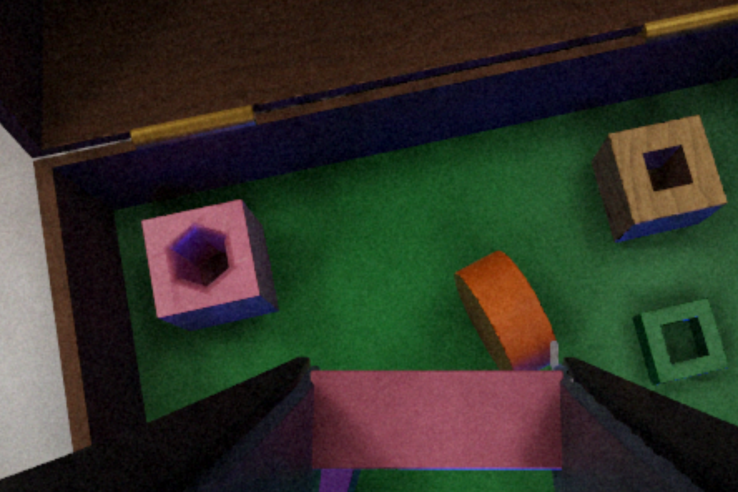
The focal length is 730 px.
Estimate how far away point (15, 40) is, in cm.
17.4
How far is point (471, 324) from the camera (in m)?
0.207
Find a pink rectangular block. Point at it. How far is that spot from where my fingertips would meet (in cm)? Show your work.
Where the fingertips would meet: pixel (436, 397), depth: about 9.8 cm
Pink rectangular block: pixel (452, 431), depth: about 8.5 cm
Ahead = object depth - fingertip depth = 8.5 - 9.8 = -1.3 cm
Right of the fingertips: about 0.2 cm
Down from the fingertips: about 0.2 cm
Distance = sqrt(ahead^2 + right^2 + down^2) = sqrt((-1.3)^2 + 0.2^2 + 0.2^2) = 1.3 cm
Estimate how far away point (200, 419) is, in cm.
6.8
